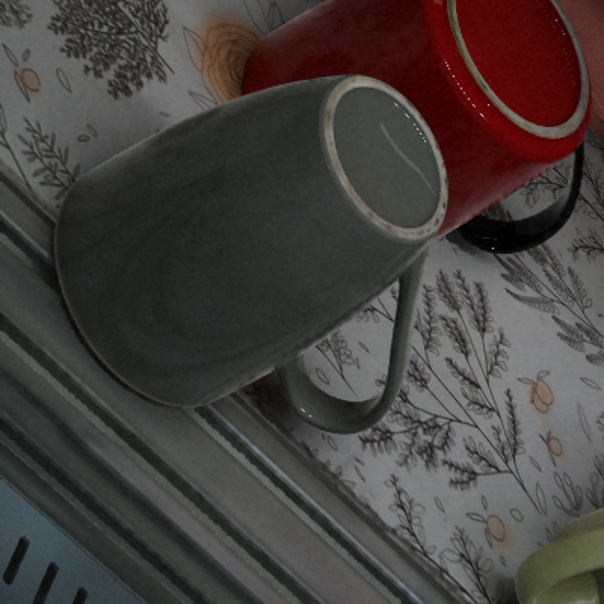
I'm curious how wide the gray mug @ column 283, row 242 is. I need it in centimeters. I'd put it at 11.4 cm.
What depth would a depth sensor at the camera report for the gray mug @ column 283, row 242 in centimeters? I'd estimate 84.7 cm.
